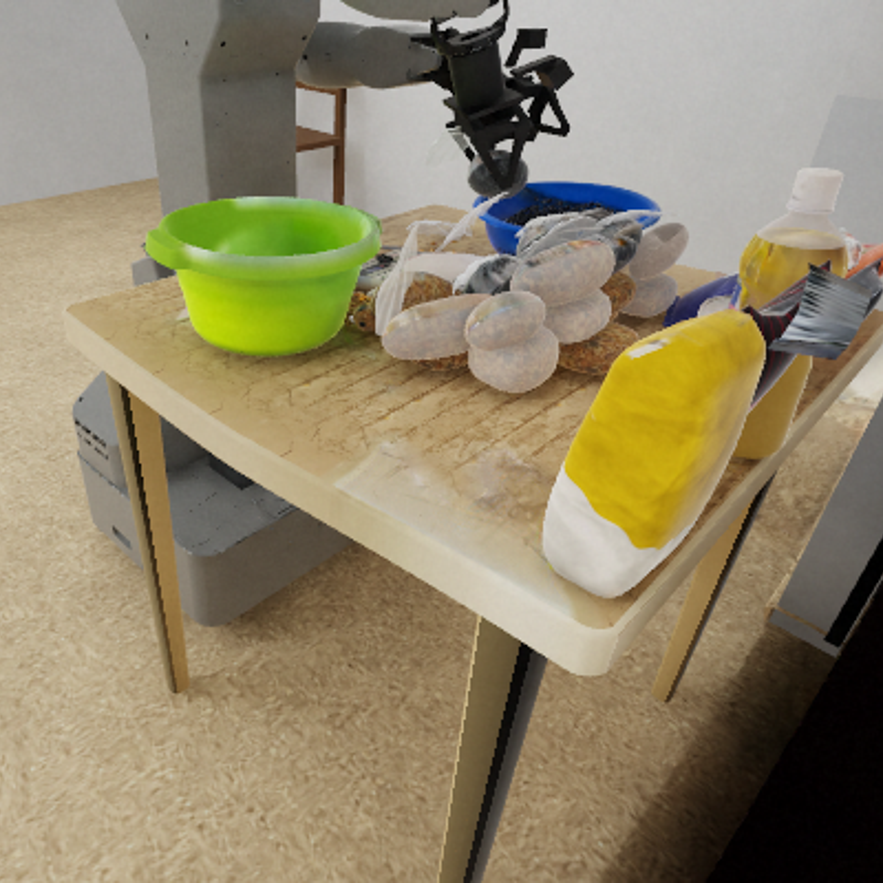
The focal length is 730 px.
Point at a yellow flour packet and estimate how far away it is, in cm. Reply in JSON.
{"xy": [678, 429], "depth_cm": 45.2}
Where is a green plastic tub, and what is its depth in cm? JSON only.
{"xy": [279, 288], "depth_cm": 79.2}
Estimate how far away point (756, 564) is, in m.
1.701
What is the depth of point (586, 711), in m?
1.355
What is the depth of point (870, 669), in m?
0.673
